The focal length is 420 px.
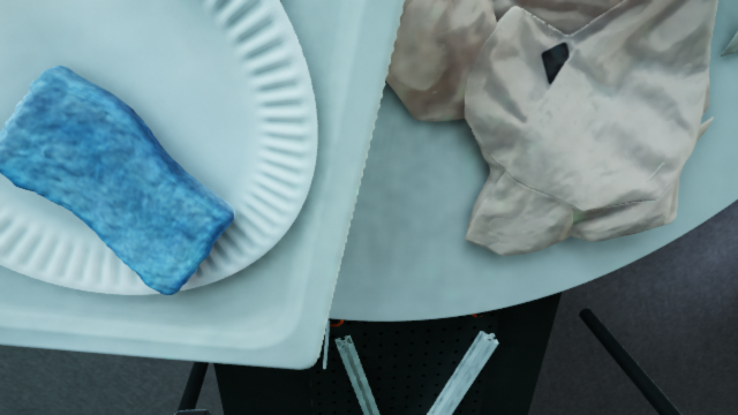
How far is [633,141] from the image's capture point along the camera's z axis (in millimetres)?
390

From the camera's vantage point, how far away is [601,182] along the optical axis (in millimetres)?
398

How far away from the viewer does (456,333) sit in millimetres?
681

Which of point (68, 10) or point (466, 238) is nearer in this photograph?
point (68, 10)

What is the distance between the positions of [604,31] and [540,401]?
1.815 metres

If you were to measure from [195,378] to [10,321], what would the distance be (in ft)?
1.264

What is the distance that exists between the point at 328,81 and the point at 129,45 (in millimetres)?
96

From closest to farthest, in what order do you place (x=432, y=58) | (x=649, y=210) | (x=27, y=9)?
(x=27, y=9), (x=432, y=58), (x=649, y=210)

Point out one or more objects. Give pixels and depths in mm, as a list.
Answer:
- blue sponge (125, 193): 219 mm

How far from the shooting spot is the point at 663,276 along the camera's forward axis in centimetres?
152.2

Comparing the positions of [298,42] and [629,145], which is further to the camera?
[629,145]

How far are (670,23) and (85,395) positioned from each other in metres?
1.936

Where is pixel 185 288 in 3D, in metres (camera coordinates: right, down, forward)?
(-0.114, 0.050, 0.260)

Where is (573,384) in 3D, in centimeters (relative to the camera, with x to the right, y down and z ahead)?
(85.5, 73.9, 175.4)

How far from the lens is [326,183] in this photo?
0.794ft

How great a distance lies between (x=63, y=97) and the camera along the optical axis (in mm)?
193

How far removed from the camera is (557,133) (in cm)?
37.9

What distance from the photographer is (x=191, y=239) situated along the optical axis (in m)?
0.230
